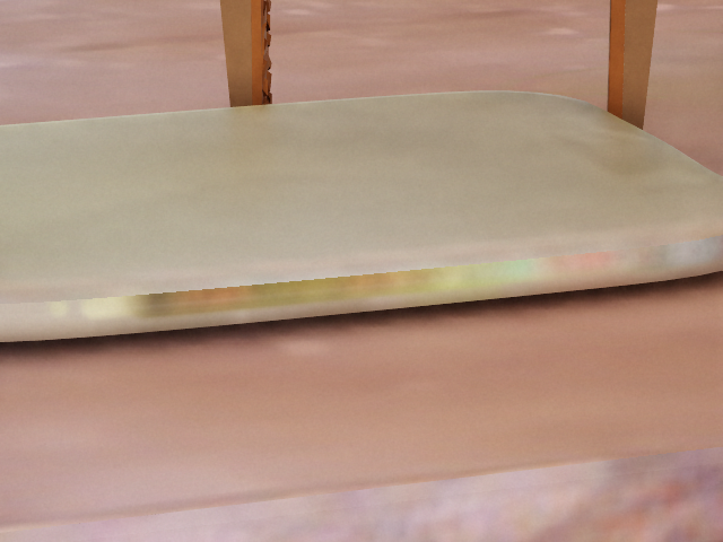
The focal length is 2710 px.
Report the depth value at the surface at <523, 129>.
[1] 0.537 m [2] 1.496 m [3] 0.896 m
[1]
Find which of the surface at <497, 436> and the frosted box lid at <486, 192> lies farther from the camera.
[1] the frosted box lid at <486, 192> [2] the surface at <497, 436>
[1]
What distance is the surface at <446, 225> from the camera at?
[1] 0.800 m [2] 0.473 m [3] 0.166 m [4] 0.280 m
[2]
